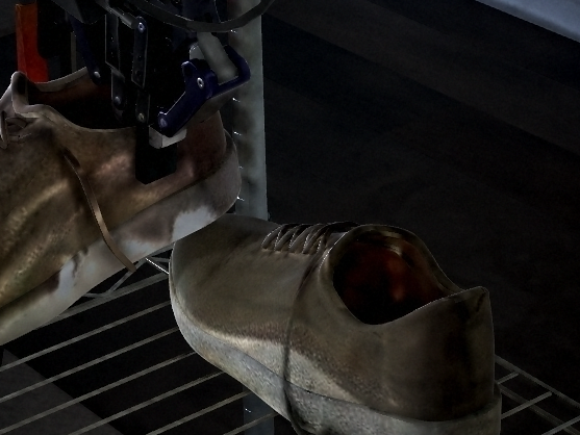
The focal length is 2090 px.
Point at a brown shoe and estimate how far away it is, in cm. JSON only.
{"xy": [331, 313], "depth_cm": 122.0}
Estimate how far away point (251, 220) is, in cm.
136.9
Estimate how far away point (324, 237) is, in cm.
125.7
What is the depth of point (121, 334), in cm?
248.0
